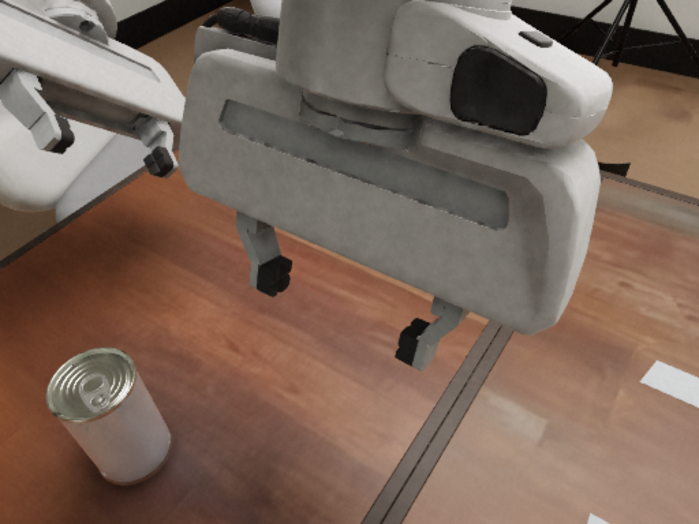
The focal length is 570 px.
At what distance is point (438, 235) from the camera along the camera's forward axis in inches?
8.96

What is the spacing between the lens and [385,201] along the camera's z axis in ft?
0.77

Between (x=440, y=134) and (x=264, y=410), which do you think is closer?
(x=440, y=134)

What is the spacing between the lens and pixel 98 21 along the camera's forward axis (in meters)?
0.42

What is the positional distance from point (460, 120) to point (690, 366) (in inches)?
14.26

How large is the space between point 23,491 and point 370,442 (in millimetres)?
244

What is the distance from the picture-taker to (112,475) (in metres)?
0.38

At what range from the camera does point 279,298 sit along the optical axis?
51.1cm

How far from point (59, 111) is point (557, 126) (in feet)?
1.14

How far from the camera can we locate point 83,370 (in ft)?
1.18

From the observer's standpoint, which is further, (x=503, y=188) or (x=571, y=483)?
(x=571, y=483)

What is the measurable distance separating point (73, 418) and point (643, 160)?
6.379ft

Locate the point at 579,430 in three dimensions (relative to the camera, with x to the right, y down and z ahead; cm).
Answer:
(16.6, 12.1, 40.8)

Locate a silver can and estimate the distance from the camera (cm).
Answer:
[123,422], 35.0 cm

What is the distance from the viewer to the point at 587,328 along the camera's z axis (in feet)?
1.55

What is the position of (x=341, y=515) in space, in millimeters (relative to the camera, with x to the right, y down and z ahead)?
(-5, 167, 373)

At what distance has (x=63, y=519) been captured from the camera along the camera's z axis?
0.38 meters

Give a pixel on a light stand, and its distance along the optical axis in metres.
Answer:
(601, 51), 1.925 metres
